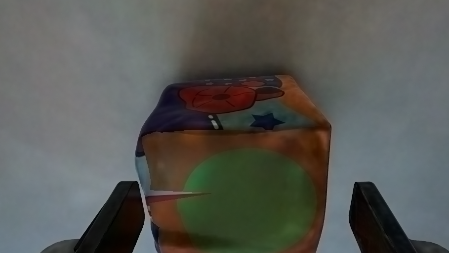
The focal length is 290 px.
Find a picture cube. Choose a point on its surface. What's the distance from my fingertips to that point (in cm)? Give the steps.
Where the fingertips would meet: pixel (245, 178), depth ≈ 13.1 cm
Picture cube: pixel (214, 212), depth ≈ 12.7 cm
Forward = object depth − fingertip depth = 12.7 − 13.1 = -0.4 cm
Right of the fingertips ≈ -1.3 cm
Down from the fingertips ≈ 1.4 cm
Total distance = √(forward² + right² + down²) = √((-0.4)² + (-1.3)² + 1.4²) = 2.0 cm
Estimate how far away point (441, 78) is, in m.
0.189
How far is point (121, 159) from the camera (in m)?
0.210
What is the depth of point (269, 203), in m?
0.126
